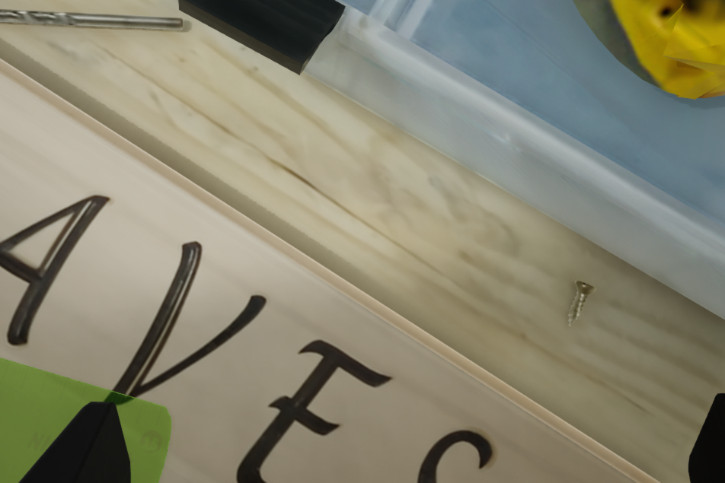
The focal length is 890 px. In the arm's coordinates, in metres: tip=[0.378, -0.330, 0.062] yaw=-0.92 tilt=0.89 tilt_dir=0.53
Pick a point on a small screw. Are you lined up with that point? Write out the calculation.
Small screw: pixel (581, 286)
Going straight down, the gripper lands at: (296, 408)
Offset right in the image ≈ 0.086 m
Offset up in the image ≈ 0.035 m
Image right, in the arm's axes = (cos(yaw), sin(yaw)) = (cos(-0.92), sin(-0.92)) = (0.606, -0.796)
Image up, in the arm's axes = (-sin(yaw), cos(yaw)) = (0.796, 0.606)
Move = offset right · image right + offset up · image up = 0.086 · (0.606, -0.796) + 0.035 · (0.796, 0.606) = (0.080, -0.047) m
Target = tip + move = (0.378, -0.330) + (0.080, -0.047) = (0.458, -0.377) m
Length of the move = √(0.080² + (-0.047)²) = 0.093 m
Lined up (within 0.02 m)? 0.093 ≥ 0.02, so no
